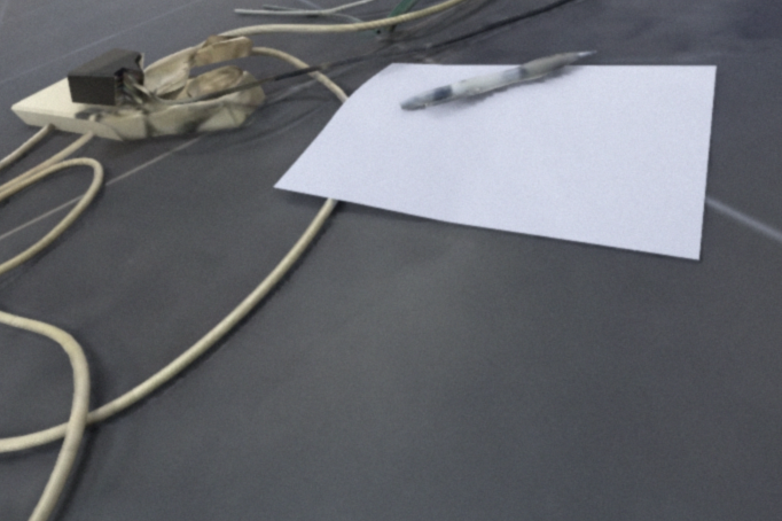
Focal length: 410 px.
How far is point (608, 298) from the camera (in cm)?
17.9
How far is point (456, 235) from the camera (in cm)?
21.9
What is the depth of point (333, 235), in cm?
23.8
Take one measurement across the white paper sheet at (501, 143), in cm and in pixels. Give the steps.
True size ~ 23.9 cm
Edges: (323, 128), (707, 162)
Size in pixels = sqrt((707 - 323)**2 + (162 - 128)**2) = 386 px
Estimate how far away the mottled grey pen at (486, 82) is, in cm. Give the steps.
True size ~ 14.6 cm
Edges: (400, 106), (596, 52)
Size in pixels = sqrt((596 - 400)**2 + (106 - 52)**2) = 203 px
Distance from the camera = focal length * true size / size in pixels = 410 * 14.6 / 203 = 29.5 cm
